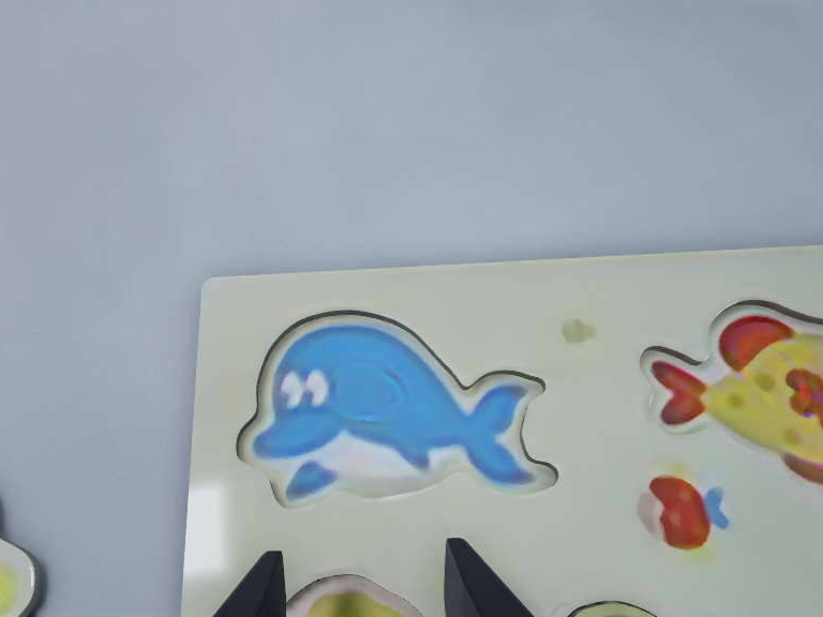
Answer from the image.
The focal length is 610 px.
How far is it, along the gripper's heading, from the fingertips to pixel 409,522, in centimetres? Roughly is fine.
~3 cm
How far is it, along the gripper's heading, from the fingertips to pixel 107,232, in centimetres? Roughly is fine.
~10 cm
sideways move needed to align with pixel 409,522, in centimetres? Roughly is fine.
1 cm to the right
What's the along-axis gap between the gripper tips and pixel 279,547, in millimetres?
~25 mm
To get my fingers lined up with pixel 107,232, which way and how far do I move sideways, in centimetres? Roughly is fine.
8 cm to the left
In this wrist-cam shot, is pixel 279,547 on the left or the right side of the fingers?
left
